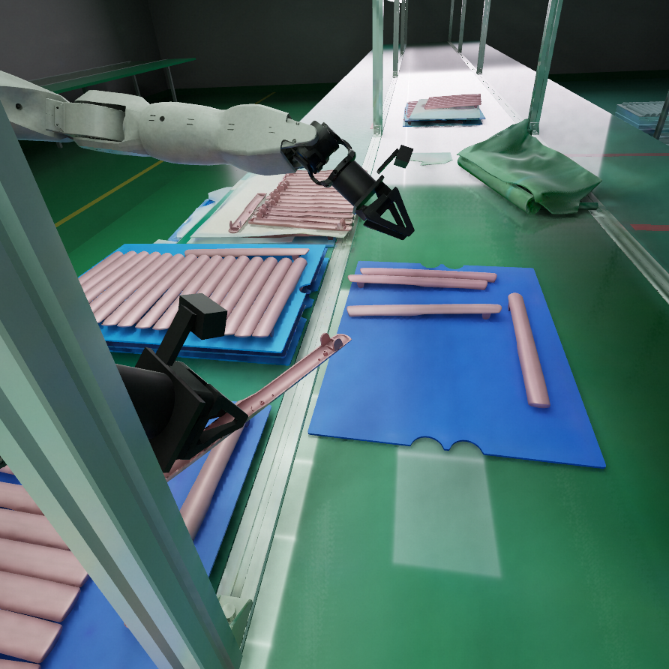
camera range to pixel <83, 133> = 78.7 cm
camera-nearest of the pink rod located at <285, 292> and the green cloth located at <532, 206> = The pink rod
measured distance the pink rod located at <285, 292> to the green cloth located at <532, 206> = 76.0 cm
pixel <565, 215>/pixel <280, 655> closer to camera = Pixel <280, 655>
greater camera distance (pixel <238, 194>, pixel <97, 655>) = Pixel <238, 194>
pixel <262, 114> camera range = 71.5 cm
